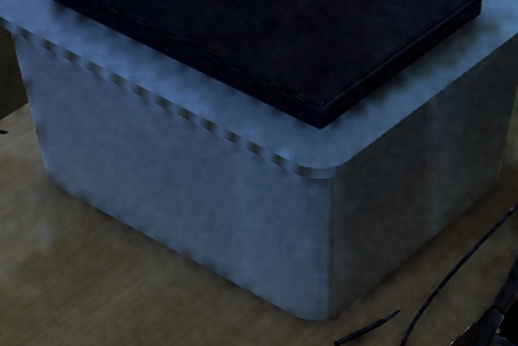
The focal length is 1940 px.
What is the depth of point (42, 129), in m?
2.03
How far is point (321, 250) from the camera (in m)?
1.85
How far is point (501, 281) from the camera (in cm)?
197.8
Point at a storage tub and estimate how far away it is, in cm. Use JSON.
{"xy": [297, 237], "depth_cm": 184.6}
